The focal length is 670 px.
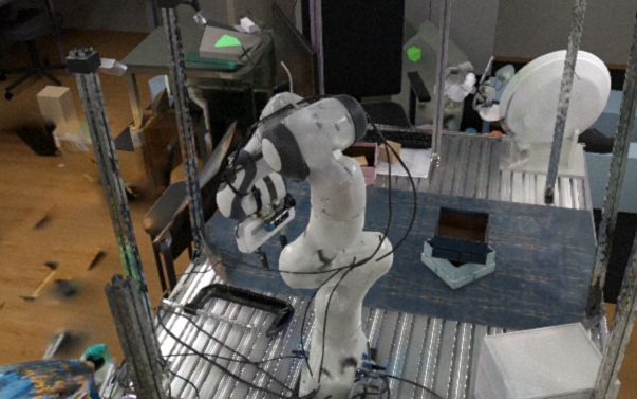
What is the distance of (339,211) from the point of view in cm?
130.0

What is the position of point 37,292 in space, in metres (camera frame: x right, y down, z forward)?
(-1.293, 0.428, 3.086)

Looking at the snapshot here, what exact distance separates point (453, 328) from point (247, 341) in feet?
1.803

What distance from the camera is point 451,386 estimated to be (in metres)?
1.651

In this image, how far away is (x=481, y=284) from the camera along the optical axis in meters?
1.934

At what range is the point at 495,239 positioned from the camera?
6.889 feet

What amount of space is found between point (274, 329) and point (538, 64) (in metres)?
1.223

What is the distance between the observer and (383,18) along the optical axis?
321.3 cm

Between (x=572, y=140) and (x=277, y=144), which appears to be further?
(x=572, y=140)

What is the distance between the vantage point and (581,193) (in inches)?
90.50

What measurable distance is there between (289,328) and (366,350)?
0.274 m

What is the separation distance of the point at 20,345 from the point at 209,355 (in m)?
1.482

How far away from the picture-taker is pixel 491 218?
2.191 m

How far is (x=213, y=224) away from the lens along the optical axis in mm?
2213

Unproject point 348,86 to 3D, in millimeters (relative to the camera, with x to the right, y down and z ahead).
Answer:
(149, -572, 3396)

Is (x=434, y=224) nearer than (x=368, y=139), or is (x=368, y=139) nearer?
(x=434, y=224)

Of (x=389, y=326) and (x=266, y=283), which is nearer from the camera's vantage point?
(x=389, y=326)
